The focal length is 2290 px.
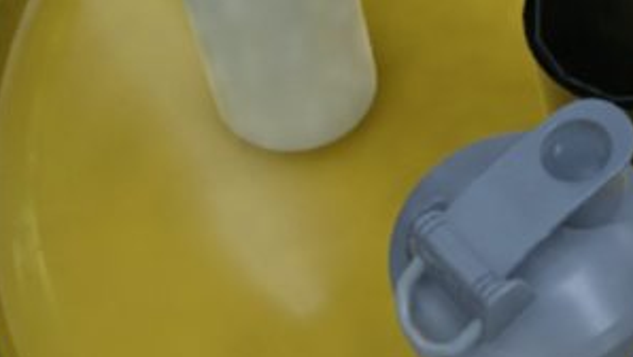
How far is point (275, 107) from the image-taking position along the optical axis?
37.72 inches

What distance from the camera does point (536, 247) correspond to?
0.733 metres

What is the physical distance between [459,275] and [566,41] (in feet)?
0.688

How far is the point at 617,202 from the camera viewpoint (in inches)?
28.82

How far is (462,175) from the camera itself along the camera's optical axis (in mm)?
757

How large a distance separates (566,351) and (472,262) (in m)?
0.042

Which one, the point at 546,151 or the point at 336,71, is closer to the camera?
the point at 546,151

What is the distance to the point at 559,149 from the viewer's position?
0.734 metres

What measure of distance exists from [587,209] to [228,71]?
0.845 feet

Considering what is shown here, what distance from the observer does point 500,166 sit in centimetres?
72.7

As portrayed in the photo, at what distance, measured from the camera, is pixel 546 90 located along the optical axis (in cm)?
84.4

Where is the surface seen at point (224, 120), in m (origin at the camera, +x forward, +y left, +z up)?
(0.998, 0.040, 0.025)

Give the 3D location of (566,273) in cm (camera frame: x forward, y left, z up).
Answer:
(72.8, -7.9, -3.0)

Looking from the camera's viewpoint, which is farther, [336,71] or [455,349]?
[336,71]

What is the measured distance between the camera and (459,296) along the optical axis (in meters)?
0.722

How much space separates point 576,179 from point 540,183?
14 millimetres
